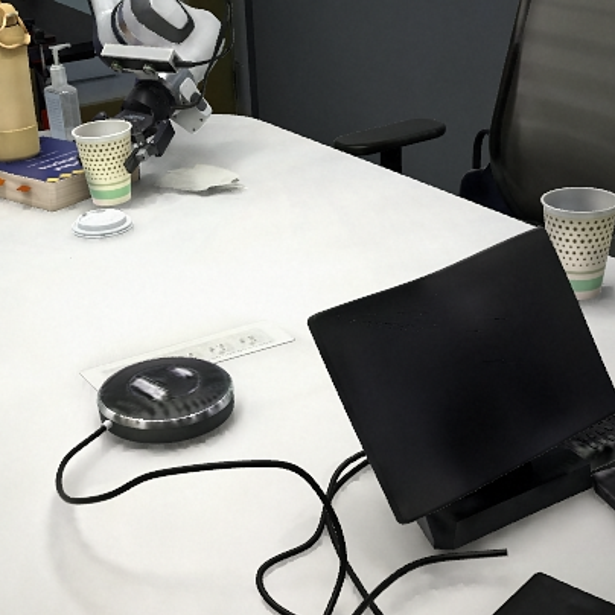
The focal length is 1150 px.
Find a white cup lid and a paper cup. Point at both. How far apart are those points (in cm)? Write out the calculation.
White cup lid: at (95, 221), depth ~ 166.8 cm
Paper cup: at (108, 148), depth ~ 172.7 cm
Offset across the image ~ 11.6 cm
Depth offset = 172.7 - 166.8 = 5.9 cm
Distance = sqrt(offset across the image**2 + depth offset**2) = sqrt(11.6**2 + 5.9**2) = 13.0 cm
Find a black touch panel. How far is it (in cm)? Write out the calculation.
Position in the image: (408, 372)
Edges: (426, 274), (529, 515)
Apparent span = sqrt((529 - 426)**2 + (515 - 274)**2) = 262 px
Actual span ~ 22.0 cm
Distance from the camera = focal length * actual span / apparent span = 1150 * 22.0 / 262 = 96.6 cm
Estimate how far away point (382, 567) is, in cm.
92.2
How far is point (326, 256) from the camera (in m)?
1.53
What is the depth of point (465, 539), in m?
0.94
